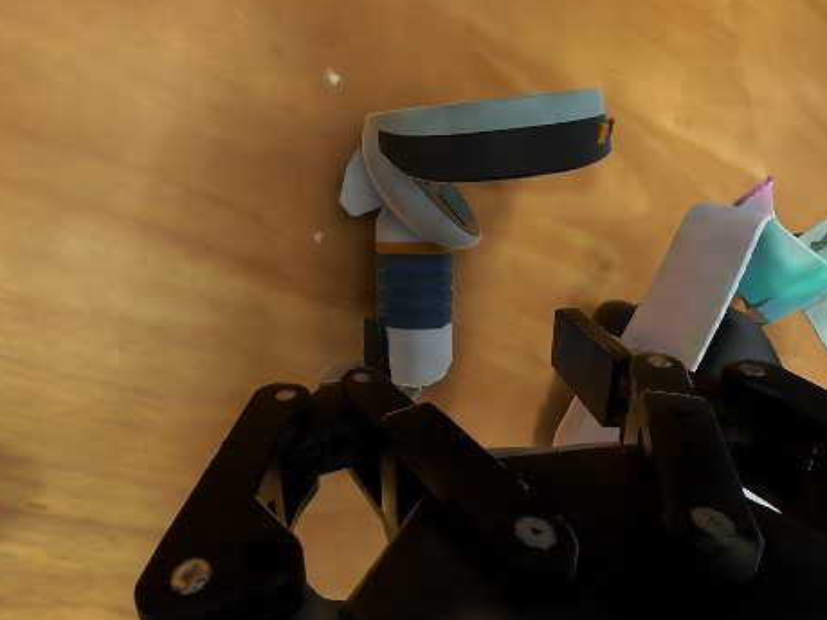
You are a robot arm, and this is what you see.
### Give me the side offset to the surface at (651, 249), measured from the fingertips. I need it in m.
0.139 to the right

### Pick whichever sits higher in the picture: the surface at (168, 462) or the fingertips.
the fingertips

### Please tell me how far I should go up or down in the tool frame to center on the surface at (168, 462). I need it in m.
0.067 down

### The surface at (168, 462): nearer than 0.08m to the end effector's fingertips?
no

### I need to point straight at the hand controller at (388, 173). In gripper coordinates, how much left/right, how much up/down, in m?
0.026 to the left, then 0.051 up

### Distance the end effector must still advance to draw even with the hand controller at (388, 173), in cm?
2.9

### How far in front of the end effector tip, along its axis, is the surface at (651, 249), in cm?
12.5

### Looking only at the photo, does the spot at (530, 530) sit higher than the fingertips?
no

